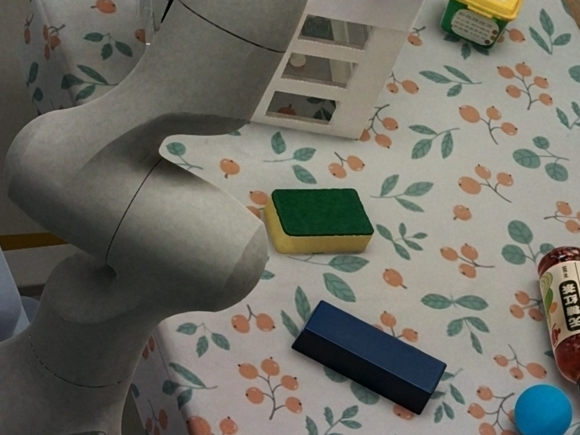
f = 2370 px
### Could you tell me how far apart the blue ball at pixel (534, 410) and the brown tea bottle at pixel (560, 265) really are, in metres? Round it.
0.2 m

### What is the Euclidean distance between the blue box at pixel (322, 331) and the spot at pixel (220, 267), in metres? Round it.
0.5 m

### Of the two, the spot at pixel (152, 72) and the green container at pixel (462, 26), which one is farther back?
The green container at pixel (462, 26)

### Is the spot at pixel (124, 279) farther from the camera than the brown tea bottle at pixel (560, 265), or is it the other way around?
The brown tea bottle at pixel (560, 265)

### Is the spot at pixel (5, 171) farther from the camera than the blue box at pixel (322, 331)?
No

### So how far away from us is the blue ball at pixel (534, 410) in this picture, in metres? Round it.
2.5 m

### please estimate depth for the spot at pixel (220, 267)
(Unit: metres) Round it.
2.1 m

